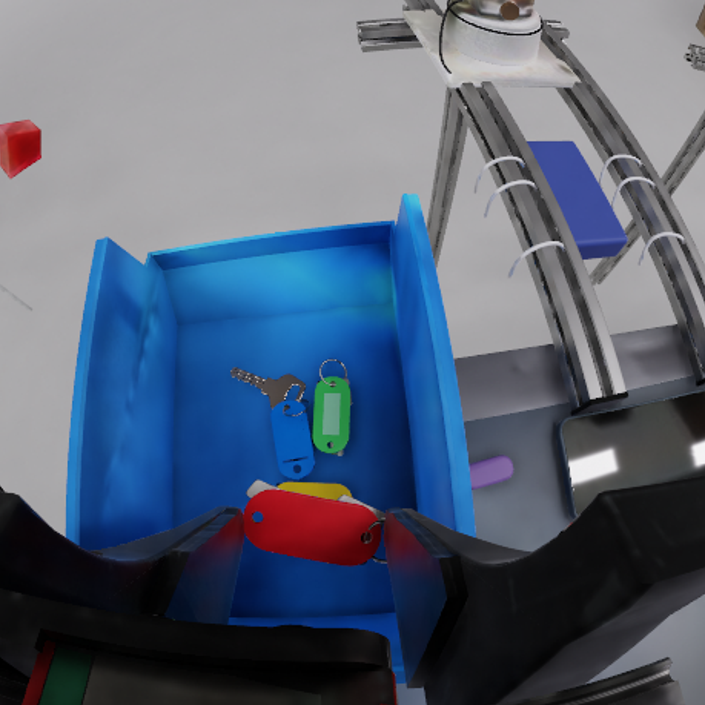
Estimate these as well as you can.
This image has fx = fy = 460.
Question: Report the point-to-point distance between point (x=231, y=429) and the red key tag @ (x=354, y=538). In mm, please.
Answer: 154

Question: Can you measure point (x=679, y=421) to the blue parts bin @ (x=174, y=398) (mm)?
Answer: 351

Question: distance camera point (x=330, y=579)
In mm, please.
Answer: 245

Question: I need to know: is the red key tag @ (x=354, y=538) over 70 millimetres from the camera?
Answer: yes

